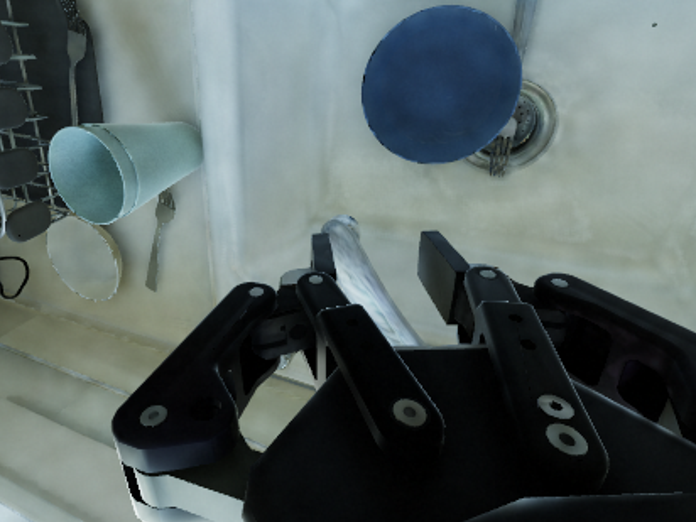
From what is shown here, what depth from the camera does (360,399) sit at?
0.08m

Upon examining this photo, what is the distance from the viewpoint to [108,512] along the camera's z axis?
390 mm

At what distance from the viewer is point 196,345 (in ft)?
0.30

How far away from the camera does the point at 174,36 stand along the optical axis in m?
0.38

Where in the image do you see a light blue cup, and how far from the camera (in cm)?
(107, 184), 36.7 cm

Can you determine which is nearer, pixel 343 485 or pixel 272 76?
pixel 343 485

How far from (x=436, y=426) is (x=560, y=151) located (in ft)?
1.76

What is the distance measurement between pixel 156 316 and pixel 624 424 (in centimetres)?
61.0

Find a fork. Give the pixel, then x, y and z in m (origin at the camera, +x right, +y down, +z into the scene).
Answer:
(73, 43), at (-0.315, -0.246, 0.386)

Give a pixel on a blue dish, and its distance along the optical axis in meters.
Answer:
(429, 100), 0.508 meters

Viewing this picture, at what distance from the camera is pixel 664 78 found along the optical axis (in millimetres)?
468

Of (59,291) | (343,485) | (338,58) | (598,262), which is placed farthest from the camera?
(59,291)

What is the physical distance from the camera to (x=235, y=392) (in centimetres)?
10.1

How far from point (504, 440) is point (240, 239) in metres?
0.42

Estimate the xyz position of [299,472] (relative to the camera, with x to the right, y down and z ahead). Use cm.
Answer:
(-1.0, 3.5, 6.9)

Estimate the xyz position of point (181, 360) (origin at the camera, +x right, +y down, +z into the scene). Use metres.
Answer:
(-0.040, 0.022, 0.087)

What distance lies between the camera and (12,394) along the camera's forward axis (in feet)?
1.68

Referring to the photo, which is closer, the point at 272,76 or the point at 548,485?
the point at 548,485

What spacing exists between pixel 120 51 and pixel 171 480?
49.2 cm

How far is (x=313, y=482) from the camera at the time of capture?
0.221 ft

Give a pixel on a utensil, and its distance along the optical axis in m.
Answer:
(522, 4), 0.461 m
